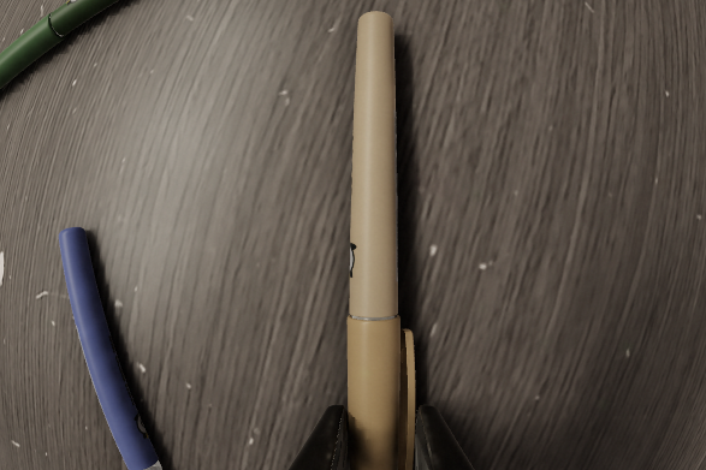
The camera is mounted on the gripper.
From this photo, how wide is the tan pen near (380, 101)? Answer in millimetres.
11 mm.
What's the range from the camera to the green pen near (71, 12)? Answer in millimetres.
93 mm.
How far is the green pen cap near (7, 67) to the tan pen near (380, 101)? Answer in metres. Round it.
0.15 m.
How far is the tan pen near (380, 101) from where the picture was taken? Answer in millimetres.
91 mm.
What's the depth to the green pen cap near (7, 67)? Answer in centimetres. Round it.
9 cm.
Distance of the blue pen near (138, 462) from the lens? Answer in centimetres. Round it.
9 cm.
